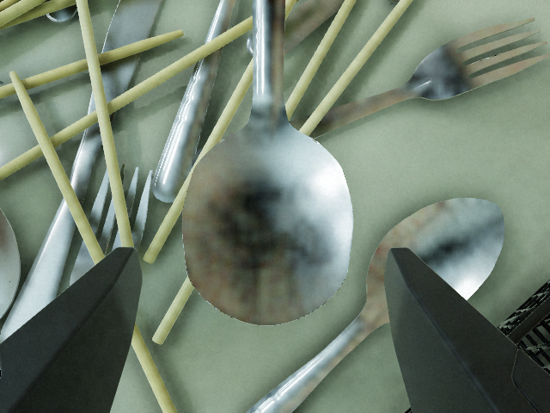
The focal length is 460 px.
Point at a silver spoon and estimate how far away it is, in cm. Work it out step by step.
Location: (290, 231)
Edges: (197, 163), (338, 163)
Apparent size = 338 - 197 = 141 px
True size ≈ 3.7 cm
Depth = focal length · true size / apparent size = 460 · 3.7 / 141 = 12.1 cm
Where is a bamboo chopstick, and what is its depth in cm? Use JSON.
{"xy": [30, 115], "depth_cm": 20.4}
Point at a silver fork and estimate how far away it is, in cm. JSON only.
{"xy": [435, 81], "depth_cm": 21.1}
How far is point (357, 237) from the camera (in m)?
0.20
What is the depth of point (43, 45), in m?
0.23
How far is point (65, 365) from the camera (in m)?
0.07
